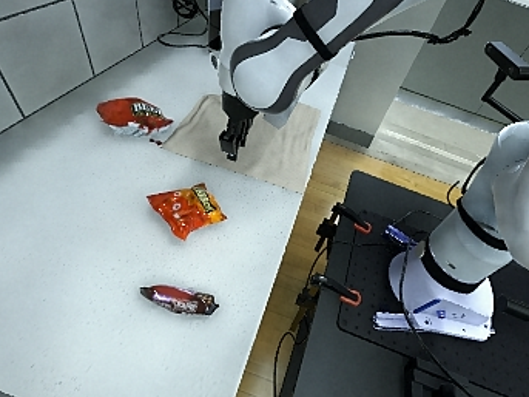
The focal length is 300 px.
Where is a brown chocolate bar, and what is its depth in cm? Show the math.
Position in the image: (207, 303)
Edge pixels: (140, 292), (215, 309)
Size in pixels = √((215 − 140)² + (309 − 292)²) = 77 px
True size ≈ 11.6 cm
Distance from the camera = focal length × true size ÷ size in pixels = 300 × 11.6 ÷ 77 = 45.2 cm
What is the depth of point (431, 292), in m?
0.550
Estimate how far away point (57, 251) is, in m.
0.491
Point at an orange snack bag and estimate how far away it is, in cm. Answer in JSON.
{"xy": [188, 209], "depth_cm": 55.1}
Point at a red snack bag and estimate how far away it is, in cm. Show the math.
Position in the image: (139, 115)
Edge pixels: (134, 97), (134, 137)
Size in pixels = 137 − 97 = 40 px
True size ≈ 8.9 cm
Distance from the camera = focal length × true size ÷ size in pixels = 300 × 8.9 ÷ 40 = 66.8 cm
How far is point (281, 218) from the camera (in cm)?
63.6
